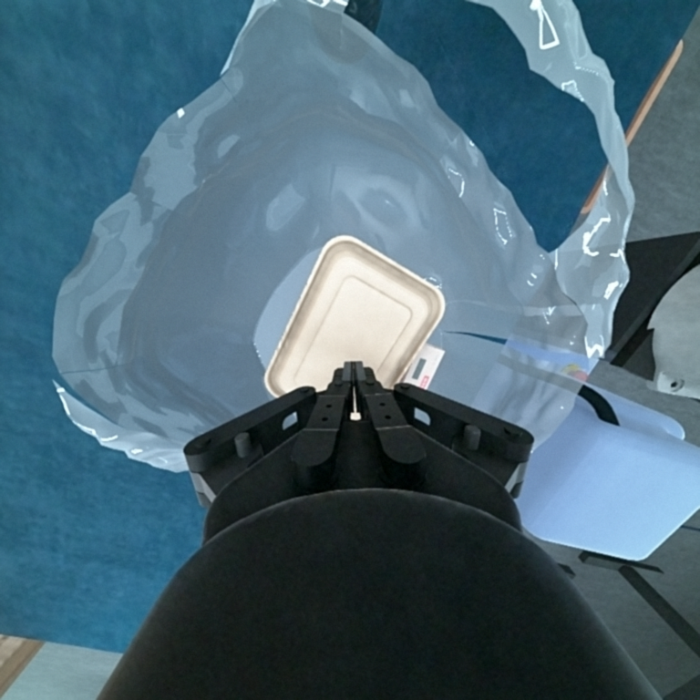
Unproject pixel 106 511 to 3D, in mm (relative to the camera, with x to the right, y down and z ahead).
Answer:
(-377, 250, 328)

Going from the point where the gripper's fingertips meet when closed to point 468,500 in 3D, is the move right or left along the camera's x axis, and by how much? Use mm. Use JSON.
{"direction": "right", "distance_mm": 27}

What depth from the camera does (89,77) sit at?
0.593ft

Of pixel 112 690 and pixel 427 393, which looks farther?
pixel 427 393

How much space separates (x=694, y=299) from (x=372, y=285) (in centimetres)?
32.9

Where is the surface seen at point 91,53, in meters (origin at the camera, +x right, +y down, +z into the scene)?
(-0.215, -0.247, 0.176)

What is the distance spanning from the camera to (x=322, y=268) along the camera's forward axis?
19.3 centimetres

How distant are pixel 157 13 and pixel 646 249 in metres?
0.546

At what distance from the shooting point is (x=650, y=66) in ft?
0.593

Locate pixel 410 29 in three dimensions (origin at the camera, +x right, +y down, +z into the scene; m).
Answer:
(0.049, -0.262, 0.173)

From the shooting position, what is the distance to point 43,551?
0.354 meters

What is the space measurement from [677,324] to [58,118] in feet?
2.062

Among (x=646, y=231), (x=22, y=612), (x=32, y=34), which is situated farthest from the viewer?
(x=646, y=231)

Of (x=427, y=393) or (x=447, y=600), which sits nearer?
(x=447, y=600)

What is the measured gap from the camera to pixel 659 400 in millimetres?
1073

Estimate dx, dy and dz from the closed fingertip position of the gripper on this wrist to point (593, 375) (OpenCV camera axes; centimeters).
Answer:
(118.0, 10.2, 87.3)

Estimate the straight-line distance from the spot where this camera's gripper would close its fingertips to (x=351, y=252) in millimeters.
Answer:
110

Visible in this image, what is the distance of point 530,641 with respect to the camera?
18 millimetres

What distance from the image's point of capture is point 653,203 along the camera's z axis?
81.9cm

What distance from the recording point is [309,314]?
19.6 centimetres

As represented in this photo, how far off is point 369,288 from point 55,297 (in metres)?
0.345

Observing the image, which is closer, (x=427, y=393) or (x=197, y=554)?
(x=197, y=554)

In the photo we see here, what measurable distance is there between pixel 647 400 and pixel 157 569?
197.2cm

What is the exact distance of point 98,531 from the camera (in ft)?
1.117

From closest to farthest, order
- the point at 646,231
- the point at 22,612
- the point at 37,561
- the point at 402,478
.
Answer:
the point at 402,478, the point at 37,561, the point at 22,612, the point at 646,231

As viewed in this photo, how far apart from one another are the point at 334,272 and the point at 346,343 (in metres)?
0.063

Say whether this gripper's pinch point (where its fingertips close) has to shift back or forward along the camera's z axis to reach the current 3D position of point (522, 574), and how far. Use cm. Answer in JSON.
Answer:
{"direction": "back", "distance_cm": 13.4}
